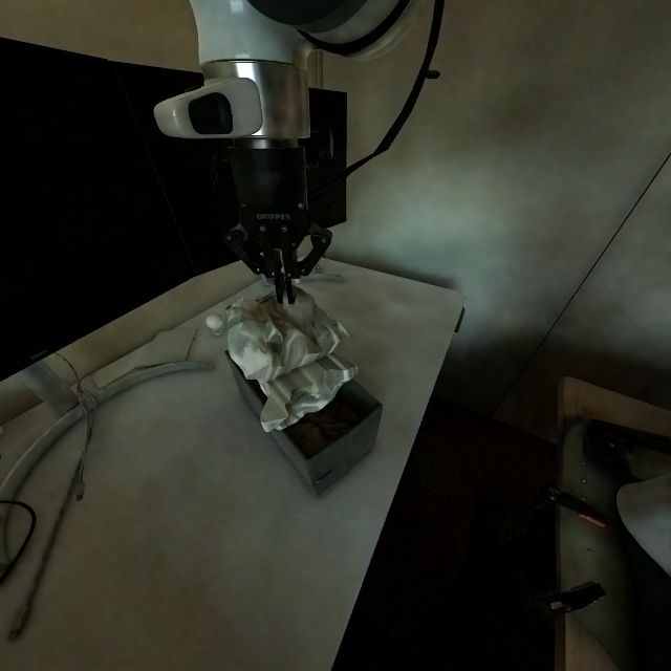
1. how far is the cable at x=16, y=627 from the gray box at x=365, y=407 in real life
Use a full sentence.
The estimated distance from the cable at x=16, y=627 to the gray box at x=365, y=407 is 51.2 cm.
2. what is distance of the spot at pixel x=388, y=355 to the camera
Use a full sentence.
The photo places the spot at pixel x=388, y=355 at a depth of 69.4 cm.
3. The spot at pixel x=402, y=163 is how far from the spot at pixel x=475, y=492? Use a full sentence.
A string stretched from the spot at pixel x=475, y=492 to the spot at pixel x=402, y=163 would measure 143.6 cm.
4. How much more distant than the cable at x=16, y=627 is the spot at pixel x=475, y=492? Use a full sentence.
Seen from the camera, the spot at pixel x=475, y=492 lies further off than the cable at x=16, y=627 by about 85.3 cm.
